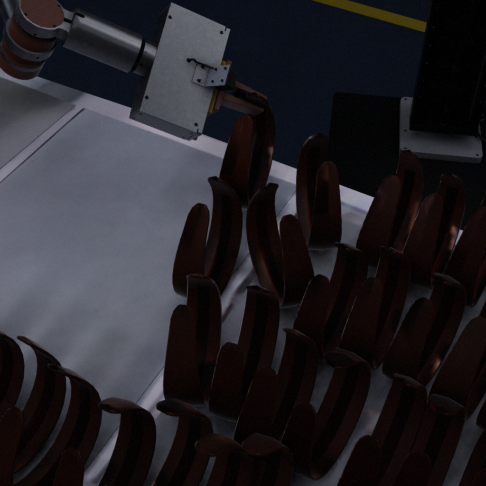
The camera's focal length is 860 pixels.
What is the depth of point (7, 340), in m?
0.89
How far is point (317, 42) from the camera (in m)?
2.78
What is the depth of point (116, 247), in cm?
111.8
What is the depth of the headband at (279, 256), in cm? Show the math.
Physical size ≈ 14.2 cm
Endpoints: (259, 189), (295, 306)
Size in pixels = sqrt((295 - 259)^2 + (306 - 189)^2) = 122 px
Distance = focal length * physical size / size in pixels = 860 * 14.2 / 122 = 100.1 cm
